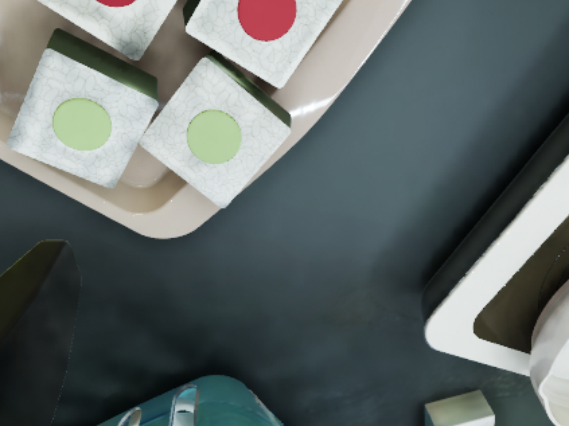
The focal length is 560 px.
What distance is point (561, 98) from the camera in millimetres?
242

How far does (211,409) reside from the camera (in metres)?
0.259

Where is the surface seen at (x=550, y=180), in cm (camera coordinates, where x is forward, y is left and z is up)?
(22.2, -10.4, 1.2)

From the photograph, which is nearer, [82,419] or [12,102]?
[12,102]

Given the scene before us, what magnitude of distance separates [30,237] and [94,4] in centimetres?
10.9

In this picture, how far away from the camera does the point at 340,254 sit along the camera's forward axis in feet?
0.878

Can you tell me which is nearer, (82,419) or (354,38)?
(354,38)

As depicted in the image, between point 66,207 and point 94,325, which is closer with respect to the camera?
point 66,207

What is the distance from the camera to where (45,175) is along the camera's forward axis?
7.96 inches

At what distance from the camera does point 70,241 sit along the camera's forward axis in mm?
235

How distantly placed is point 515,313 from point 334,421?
0.448ft

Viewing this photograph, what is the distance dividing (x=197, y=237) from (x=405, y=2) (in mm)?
126

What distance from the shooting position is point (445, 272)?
0.850 feet

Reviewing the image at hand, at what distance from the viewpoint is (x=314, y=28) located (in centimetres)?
18.1

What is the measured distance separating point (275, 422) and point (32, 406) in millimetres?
226

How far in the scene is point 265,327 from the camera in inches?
11.23

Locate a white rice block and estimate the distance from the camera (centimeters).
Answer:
(462,414), 33.8 centimeters

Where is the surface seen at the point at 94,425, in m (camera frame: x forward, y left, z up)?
(0.303, 0.104, -0.116)
